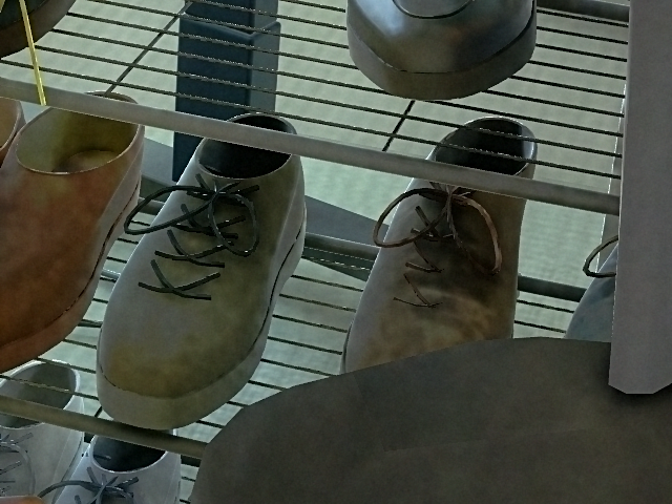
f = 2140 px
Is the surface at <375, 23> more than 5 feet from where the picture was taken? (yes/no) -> no
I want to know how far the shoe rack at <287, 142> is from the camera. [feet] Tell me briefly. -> 3.7 feet, roughly.
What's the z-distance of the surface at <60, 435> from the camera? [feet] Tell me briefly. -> Estimated at 5.0 feet.
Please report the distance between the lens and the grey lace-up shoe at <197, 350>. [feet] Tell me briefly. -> Maybe 4.1 feet.
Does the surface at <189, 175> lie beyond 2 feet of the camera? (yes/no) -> yes
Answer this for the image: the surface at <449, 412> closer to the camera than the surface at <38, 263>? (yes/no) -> yes
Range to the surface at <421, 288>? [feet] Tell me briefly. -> I'd say 4.3 feet.
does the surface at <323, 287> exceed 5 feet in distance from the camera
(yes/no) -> yes
